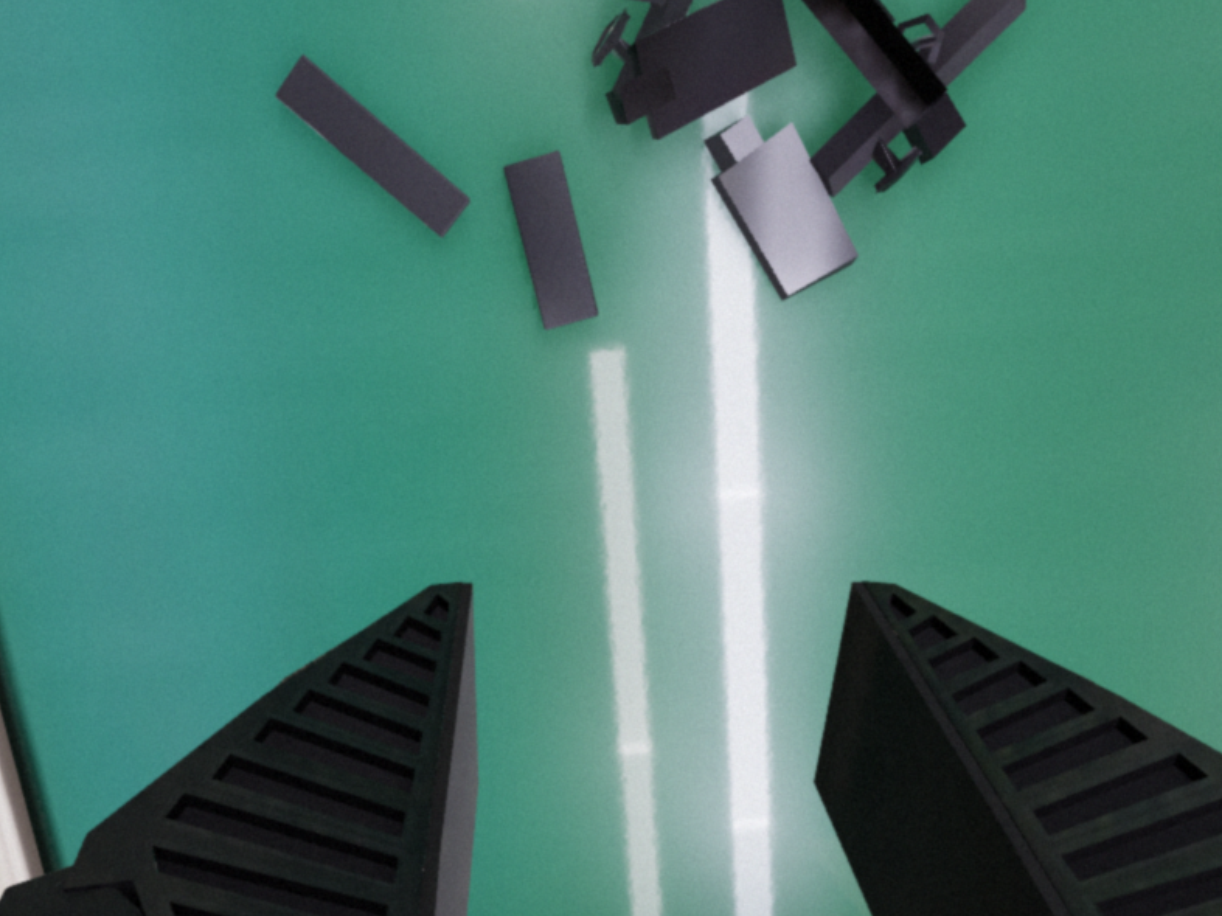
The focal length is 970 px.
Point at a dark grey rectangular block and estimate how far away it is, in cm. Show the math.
Position in the image: (801, 221)
Opposite edges: (736, 121), (817, 282)
Span in the image = sqrt((817 - 736)**2 + (282 - 121)**2) = 180 px
Real span ~ 3.4 cm
Depth = focal length * real span / span in the image = 970 * 3.4 / 180 = 18.3 cm
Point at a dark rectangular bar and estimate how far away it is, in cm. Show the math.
Position in the image: (542, 249)
Opposite edges: (531, 158), (572, 322)
Span in the image = sqrt((572 - 531)**2 + (322 - 158)**2) = 169 px
Real span ~ 3.1 cm
Depth = focal length * real span / span in the image = 970 * 3.1 / 169 = 17.8 cm
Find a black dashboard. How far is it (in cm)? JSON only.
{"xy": [892, 76], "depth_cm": 16.5}
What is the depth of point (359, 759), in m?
0.078
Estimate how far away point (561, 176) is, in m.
0.182
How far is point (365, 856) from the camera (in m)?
0.069
